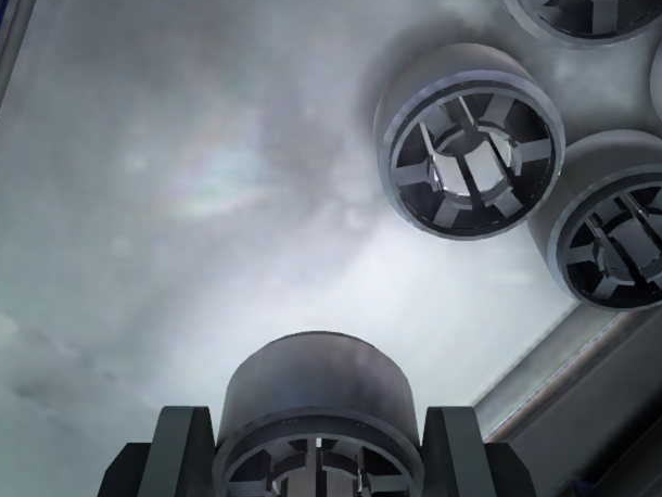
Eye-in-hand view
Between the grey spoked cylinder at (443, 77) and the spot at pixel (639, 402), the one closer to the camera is the grey spoked cylinder at (443, 77).
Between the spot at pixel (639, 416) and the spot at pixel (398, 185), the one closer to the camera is the spot at pixel (398, 185).
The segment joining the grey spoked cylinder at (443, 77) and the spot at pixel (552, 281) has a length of 0.074 m.
